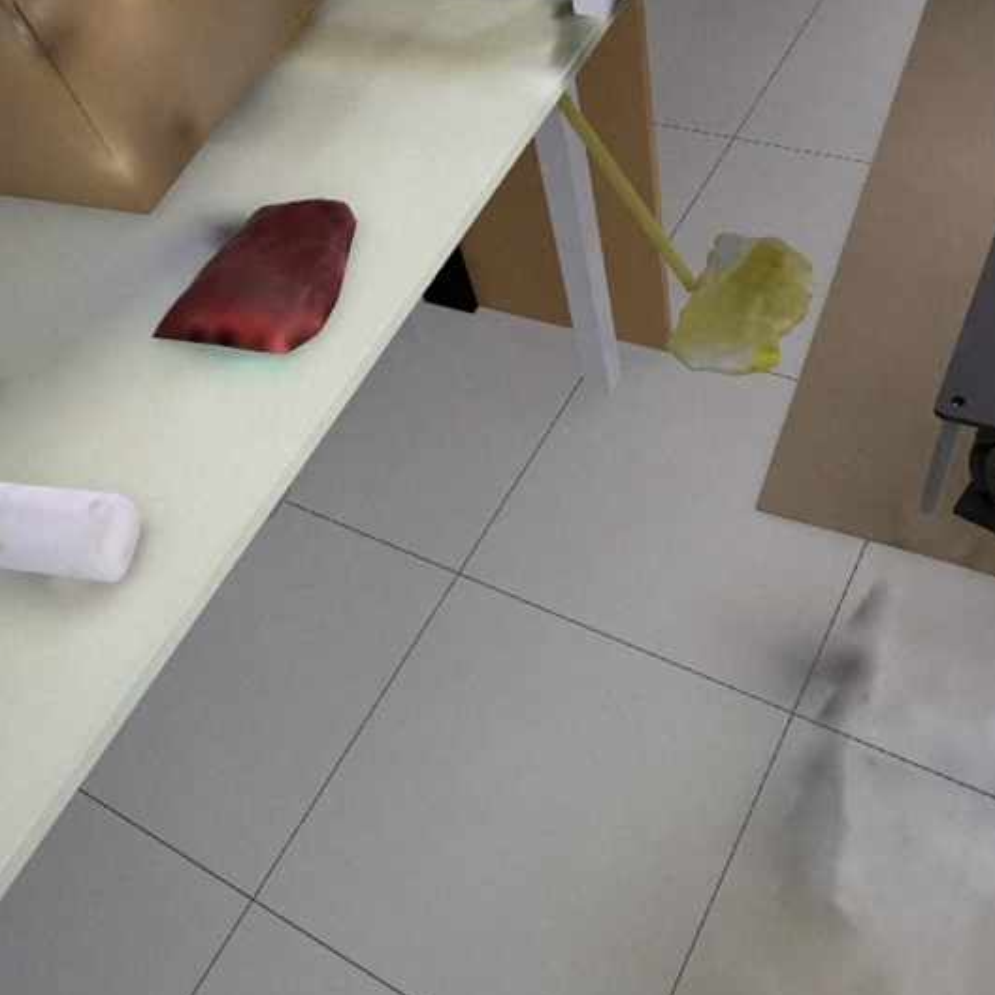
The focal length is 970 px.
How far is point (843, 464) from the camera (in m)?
1.295
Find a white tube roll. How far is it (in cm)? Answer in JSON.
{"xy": [12, 515], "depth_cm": 39.7}
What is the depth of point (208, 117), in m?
0.558
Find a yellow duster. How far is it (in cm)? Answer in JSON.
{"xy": [709, 332], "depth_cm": 69.5}
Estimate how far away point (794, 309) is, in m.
0.687
